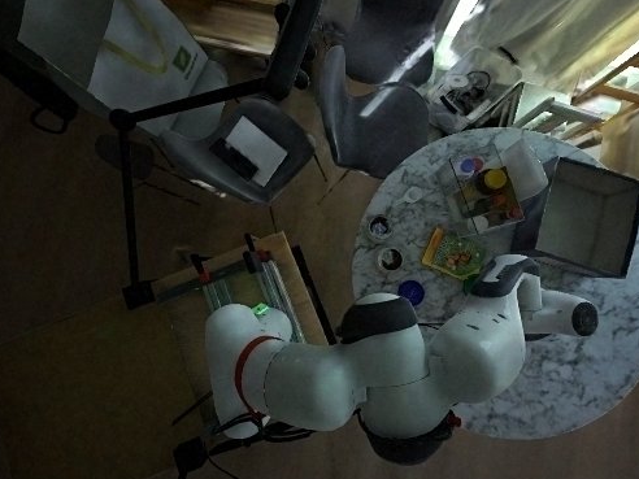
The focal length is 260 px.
### Who's farther from the camera here, the black flat rectangle near column 234, row 156 or the point at column 403, row 226?
The black flat rectangle near column 234, row 156 is the more distant one.

### the depth at the counting book near column 451, row 253 (centimetres)?
It's roughly 88.1 cm from the lens.

### Range to the point at column 35, row 87 (centimetres)?
Roughly 91.5 cm from the viewpoint.

### Let me know the depth of the point at column 55, row 25. Give it in centimetres.
Around 87.2 cm.

### Estimate depth: the point at column 101, row 142. Give it in centimetres.
Looks like 103.6 cm.

### What's the depth of the point at column 205, row 177 in this frame (centimetres)?
Roughly 90.4 cm.

### What's the depth of the point at column 16, row 69 in this frame (centimetres)?
The point at column 16, row 69 sits about 85.4 cm away.

### Estimate the true distance between the counting book near column 451, row 253 and the black flat rectangle near column 234, row 156. Give it in centimetres.
It's about 100.6 cm.

